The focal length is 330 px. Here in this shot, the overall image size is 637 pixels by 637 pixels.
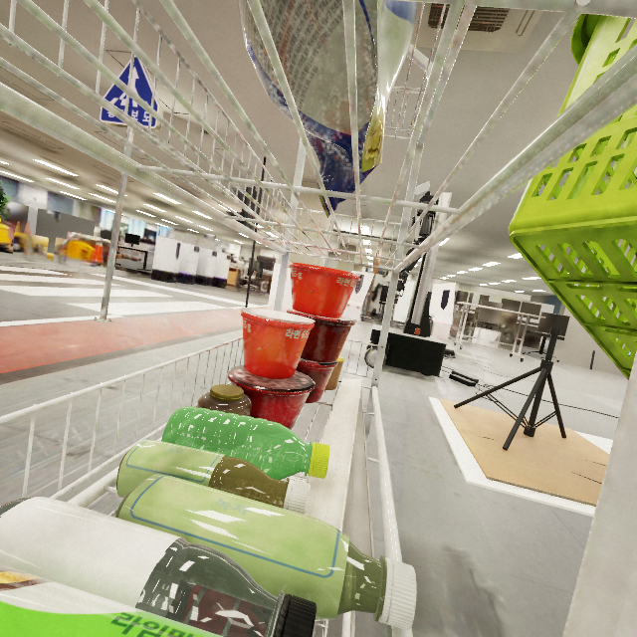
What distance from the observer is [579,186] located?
0.24 m

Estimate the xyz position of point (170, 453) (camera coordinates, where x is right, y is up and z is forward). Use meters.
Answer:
(-0.121, -0.110, 0.270)

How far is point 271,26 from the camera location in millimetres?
192

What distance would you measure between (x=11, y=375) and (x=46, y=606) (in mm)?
1637

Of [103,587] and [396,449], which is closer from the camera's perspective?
[103,587]

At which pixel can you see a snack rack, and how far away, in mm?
(622,95), 86 mm

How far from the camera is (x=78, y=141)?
8.02 inches

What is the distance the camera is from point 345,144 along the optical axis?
0.871 ft

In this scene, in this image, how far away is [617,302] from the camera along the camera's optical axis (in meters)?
0.20

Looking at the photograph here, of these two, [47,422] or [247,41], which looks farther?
[47,422]

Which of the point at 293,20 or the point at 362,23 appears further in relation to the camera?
the point at 293,20

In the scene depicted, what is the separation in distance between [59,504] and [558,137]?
11.62 inches

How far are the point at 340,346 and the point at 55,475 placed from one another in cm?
79.9

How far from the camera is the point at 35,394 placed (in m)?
1.19

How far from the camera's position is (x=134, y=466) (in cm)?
25.7

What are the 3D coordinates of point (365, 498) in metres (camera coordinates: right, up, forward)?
(0.047, -0.177, 0.325)

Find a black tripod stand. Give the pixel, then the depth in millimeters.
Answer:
(529, 427), 1669 millimeters

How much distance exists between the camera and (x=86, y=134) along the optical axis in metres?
0.21

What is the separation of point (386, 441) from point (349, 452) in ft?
3.44
